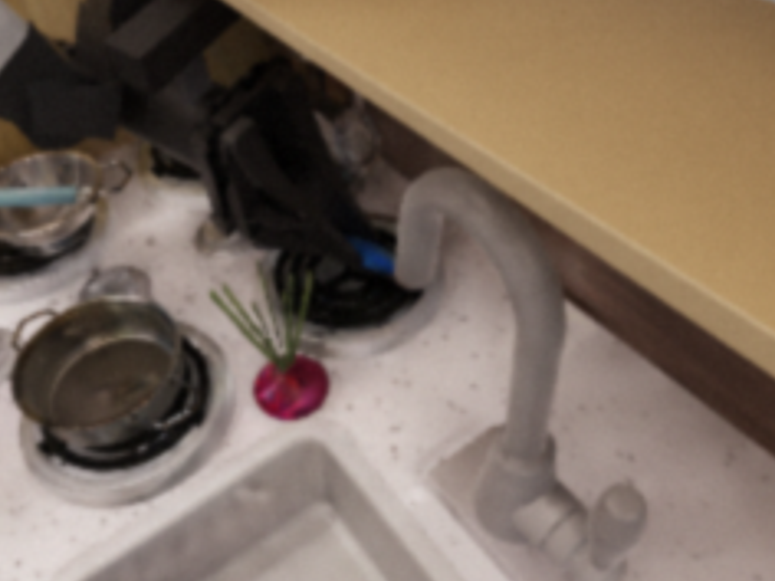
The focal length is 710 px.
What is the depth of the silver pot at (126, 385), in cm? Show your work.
Actual span ~ 9.9 cm
Edge pixels: (13, 396), (180, 345)
Apparent span = sqrt((180 - 13)**2 + (396 - 345)**2) = 175 px
Distance = focal length * actual span / apparent span = 710 * 9.9 / 175 = 40.2 cm
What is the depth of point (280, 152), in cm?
46.5
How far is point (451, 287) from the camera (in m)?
0.494
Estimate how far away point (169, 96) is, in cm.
44.4
